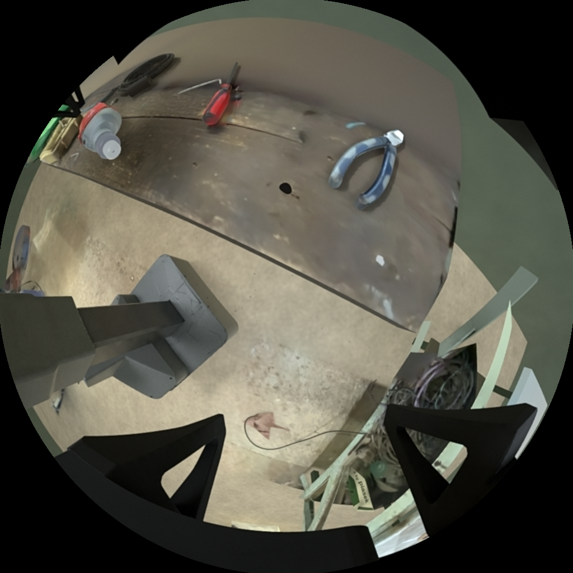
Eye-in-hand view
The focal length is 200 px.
Query: Determine whether pixel (173, 374) is located at a distance greater than 16 inches from the camera. (Y/N)
Result: Y.
Query: Compute the depth difference, pixel (437, 391) minus pixel (113, 306). I need it in inches.
Result: 6.0 inches.
Query: Depth of pixel (159, 322) from the viewer? I need it in inches.
Result: 23.7 inches.
Query: Quick check: how far is pixel (113, 306) from pixel (173, 374)? I need it in inches.
Result: 15.0 inches.
